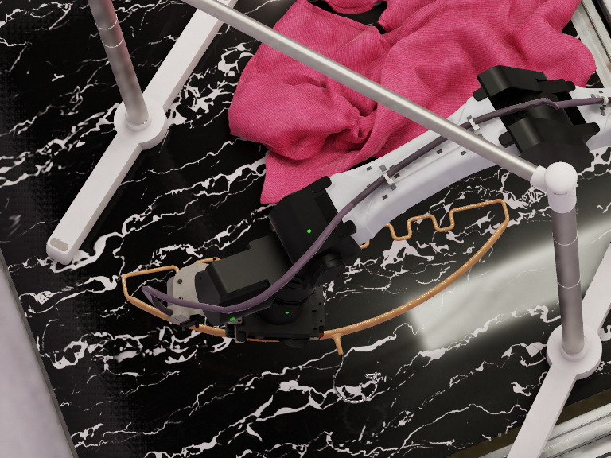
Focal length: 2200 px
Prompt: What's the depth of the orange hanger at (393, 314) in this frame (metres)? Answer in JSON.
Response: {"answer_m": 2.36}

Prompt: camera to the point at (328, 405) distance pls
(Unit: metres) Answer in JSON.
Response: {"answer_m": 2.41}

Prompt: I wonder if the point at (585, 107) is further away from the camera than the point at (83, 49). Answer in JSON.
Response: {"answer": false}

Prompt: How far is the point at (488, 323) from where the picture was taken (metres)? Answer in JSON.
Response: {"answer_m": 2.42}

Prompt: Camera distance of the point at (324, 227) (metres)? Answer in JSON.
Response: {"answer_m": 2.10}

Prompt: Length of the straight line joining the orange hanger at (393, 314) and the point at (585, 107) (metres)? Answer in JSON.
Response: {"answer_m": 0.33}

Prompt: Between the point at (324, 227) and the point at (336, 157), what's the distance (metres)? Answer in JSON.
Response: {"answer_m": 0.40}

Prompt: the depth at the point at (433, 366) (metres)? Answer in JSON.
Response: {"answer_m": 2.41}

